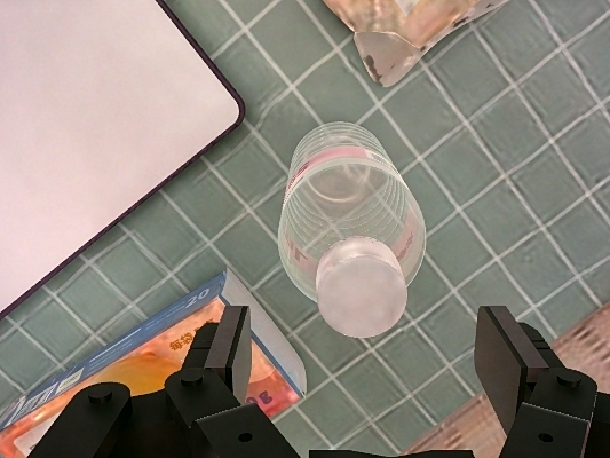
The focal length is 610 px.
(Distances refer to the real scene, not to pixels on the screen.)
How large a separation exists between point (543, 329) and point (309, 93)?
245 millimetres

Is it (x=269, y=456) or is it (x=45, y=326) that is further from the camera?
(x=45, y=326)

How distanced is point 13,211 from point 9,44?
111 mm

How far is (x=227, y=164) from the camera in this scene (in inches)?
16.46

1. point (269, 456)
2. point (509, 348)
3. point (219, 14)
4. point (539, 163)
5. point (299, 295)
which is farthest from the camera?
point (299, 295)

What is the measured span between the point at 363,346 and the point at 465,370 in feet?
0.266

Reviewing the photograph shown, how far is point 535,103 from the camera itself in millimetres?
402

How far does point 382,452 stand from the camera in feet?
1.594

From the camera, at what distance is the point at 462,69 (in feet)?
1.301

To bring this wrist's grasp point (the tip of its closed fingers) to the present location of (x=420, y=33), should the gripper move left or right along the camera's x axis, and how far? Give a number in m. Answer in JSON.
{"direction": "right", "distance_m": 0.053}

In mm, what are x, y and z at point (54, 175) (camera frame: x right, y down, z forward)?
(-170, -36, 415)

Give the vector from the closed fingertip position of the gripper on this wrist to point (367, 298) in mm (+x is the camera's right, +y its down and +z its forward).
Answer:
(4, -8, 25)

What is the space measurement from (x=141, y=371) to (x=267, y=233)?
0.125 meters

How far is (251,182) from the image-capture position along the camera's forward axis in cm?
42.2

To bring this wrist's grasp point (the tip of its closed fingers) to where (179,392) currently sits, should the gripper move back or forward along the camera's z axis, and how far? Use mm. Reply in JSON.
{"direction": "back", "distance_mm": 49}

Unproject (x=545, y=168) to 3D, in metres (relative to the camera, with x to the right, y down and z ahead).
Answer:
(0.166, -0.041, 0.415)

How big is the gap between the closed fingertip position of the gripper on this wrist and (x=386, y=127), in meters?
0.252

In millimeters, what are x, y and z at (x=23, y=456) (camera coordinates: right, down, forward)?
(-200, 161, 435)

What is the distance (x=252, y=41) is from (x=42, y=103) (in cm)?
14.3

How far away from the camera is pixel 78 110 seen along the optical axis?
40.2cm

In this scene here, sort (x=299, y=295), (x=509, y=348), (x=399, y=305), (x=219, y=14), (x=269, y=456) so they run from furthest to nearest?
(x=299, y=295) → (x=219, y=14) → (x=399, y=305) → (x=509, y=348) → (x=269, y=456)

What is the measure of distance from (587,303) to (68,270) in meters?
0.381

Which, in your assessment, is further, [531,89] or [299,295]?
[299,295]

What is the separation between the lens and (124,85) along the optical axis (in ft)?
1.301

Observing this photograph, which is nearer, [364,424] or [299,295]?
[299,295]

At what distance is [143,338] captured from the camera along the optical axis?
41.6 cm

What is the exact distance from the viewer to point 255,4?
15.23 inches
